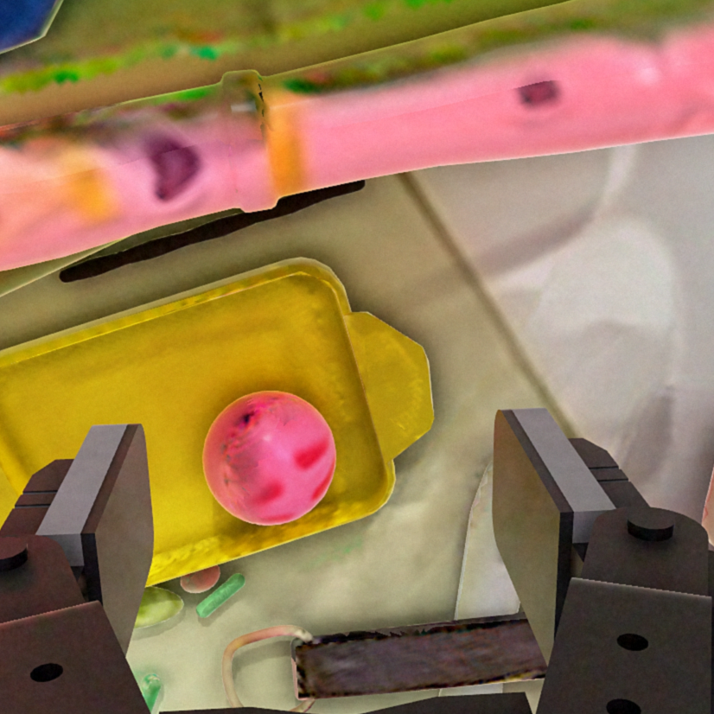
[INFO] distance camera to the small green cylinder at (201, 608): 12 in
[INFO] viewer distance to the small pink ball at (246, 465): 10 in
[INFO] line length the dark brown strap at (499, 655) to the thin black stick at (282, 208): 6 in
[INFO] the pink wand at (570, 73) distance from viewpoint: 8 in
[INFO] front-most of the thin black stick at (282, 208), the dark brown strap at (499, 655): the thin black stick
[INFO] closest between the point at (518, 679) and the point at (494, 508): the point at (494, 508)
